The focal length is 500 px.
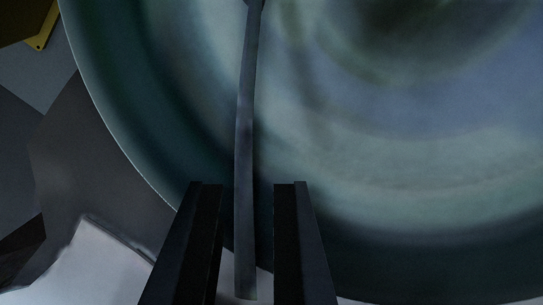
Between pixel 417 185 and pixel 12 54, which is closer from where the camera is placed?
pixel 417 185

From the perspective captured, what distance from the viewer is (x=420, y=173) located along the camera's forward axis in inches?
8.09

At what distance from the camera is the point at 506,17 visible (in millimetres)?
174

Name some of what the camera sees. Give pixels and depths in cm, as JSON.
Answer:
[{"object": "spoon", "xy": [243, 250], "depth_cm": 21.0}]

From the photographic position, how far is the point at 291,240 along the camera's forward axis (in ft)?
0.497

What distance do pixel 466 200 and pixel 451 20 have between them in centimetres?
7.1

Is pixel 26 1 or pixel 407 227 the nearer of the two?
pixel 407 227

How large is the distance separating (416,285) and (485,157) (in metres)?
0.058

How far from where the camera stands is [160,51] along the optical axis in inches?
7.73

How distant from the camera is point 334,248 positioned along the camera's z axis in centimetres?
21.0

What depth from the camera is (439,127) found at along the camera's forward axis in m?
0.196

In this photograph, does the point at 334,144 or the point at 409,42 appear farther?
the point at 334,144

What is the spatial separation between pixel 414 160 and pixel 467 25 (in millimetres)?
56

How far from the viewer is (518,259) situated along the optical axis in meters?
0.191

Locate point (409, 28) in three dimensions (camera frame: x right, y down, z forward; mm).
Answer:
(50, -45, 182)

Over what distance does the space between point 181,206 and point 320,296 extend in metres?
0.060

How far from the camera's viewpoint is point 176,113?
204mm

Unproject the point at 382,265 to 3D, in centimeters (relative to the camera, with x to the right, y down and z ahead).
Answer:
(4.5, 4.7, 20.7)
